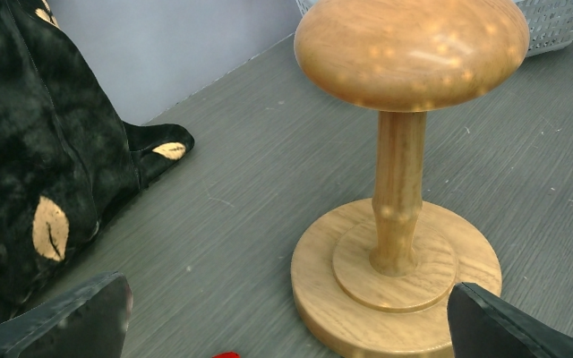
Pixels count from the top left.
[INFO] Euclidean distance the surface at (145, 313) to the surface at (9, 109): 17.8 centimeters
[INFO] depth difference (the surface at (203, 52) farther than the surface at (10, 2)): 34.6 centimeters
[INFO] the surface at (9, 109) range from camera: 37.5 centimeters
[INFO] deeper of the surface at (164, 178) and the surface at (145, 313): the surface at (164, 178)
